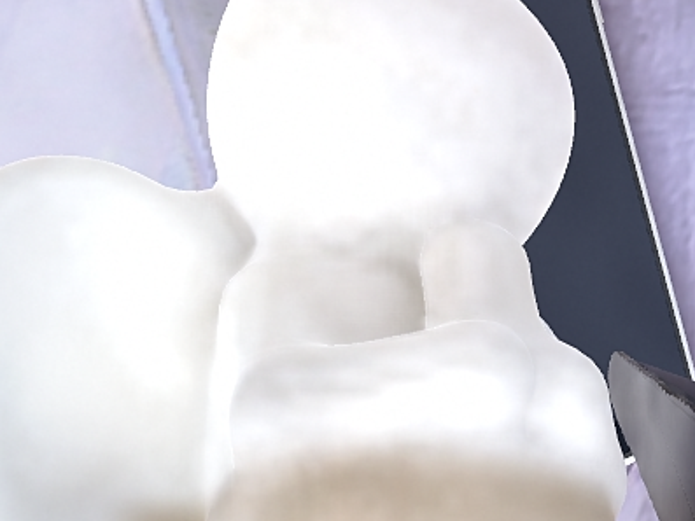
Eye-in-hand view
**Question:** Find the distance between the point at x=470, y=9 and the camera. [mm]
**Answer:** 137 mm

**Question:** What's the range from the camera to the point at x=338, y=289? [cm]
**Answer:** 13.4 cm

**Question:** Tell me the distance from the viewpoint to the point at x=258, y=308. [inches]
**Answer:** 5.1 in

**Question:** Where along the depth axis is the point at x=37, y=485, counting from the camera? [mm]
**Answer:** 134 mm

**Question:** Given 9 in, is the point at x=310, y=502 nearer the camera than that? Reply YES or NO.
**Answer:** YES

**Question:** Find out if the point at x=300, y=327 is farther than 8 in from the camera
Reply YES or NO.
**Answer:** NO

